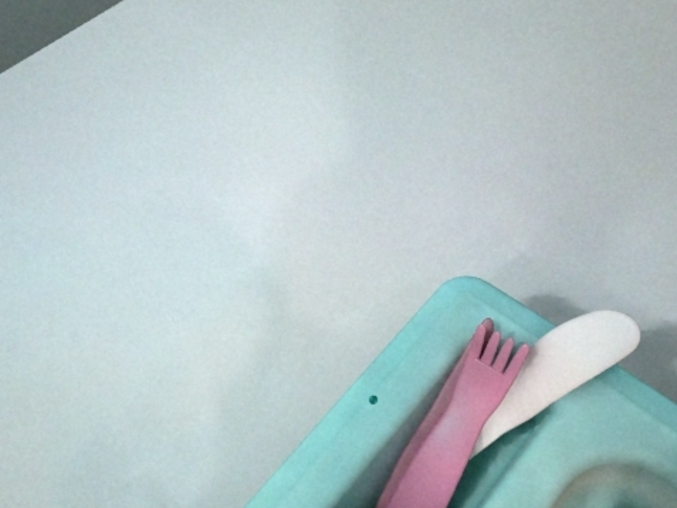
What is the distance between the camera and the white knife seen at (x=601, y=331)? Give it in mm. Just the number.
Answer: 203
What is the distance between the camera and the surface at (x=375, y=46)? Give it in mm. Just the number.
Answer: 474
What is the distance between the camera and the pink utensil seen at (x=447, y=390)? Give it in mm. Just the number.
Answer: 232
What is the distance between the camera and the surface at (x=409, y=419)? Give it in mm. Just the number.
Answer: 226
